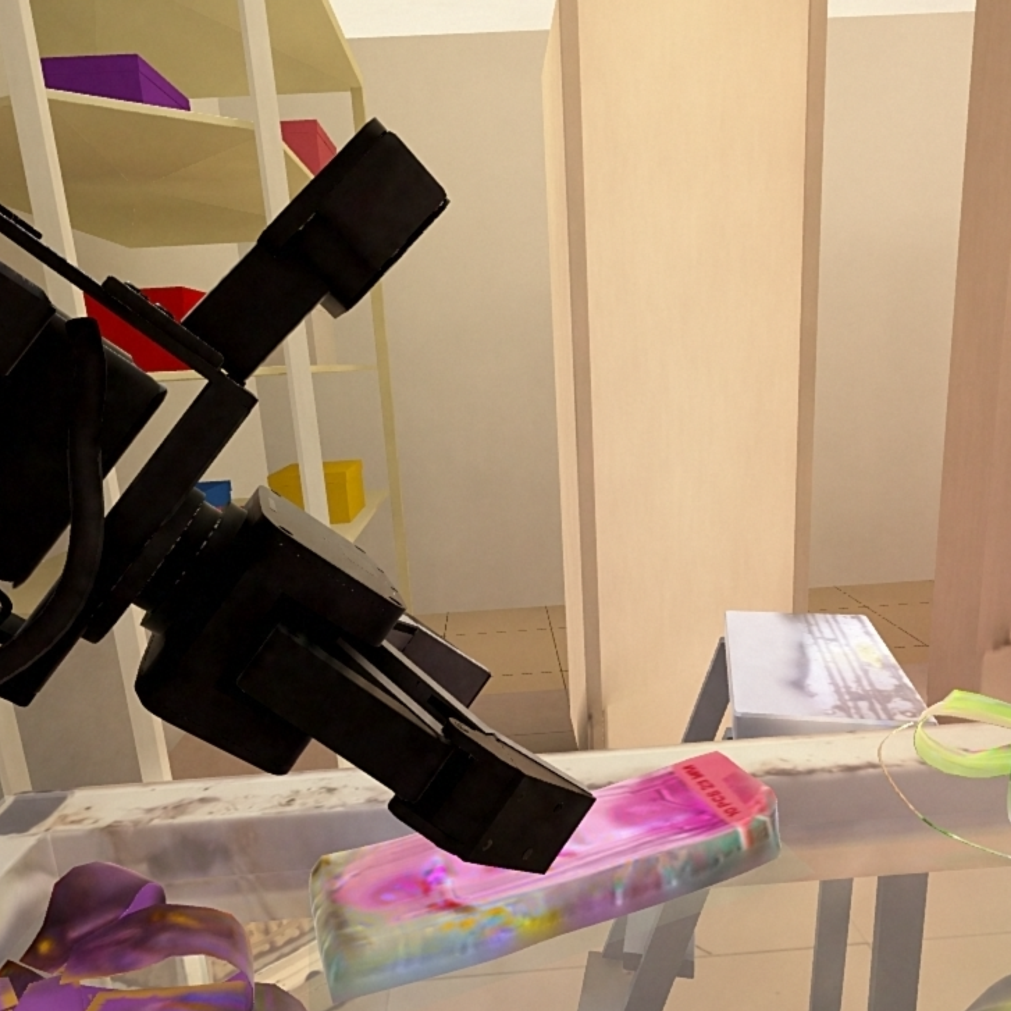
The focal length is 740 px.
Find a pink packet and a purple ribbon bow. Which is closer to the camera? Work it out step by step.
Pink packet: pixel (395, 936), depth ~ 22.5 cm
Purple ribbon bow: pixel (145, 931), depth ~ 20.4 cm
Comparison: 20.4 < 22.5
Closer: purple ribbon bow
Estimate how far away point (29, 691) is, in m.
0.19
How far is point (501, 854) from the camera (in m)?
0.19
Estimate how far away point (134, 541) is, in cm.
18.7
